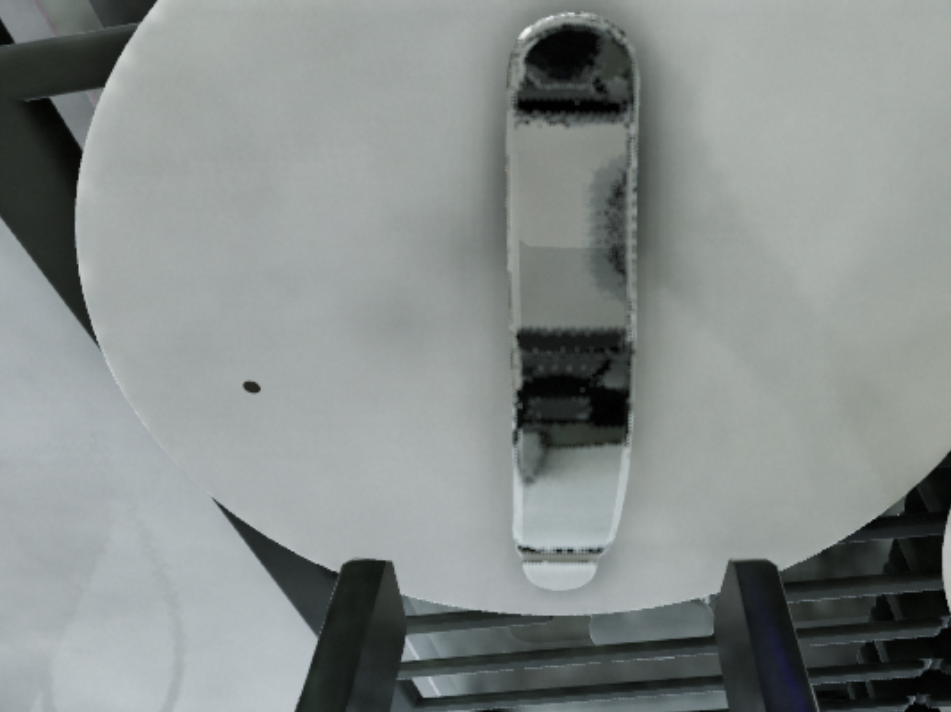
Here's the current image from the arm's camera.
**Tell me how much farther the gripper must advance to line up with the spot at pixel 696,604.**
9.3 cm

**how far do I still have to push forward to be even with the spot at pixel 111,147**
4.9 cm

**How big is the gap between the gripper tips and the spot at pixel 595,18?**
8.8 cm

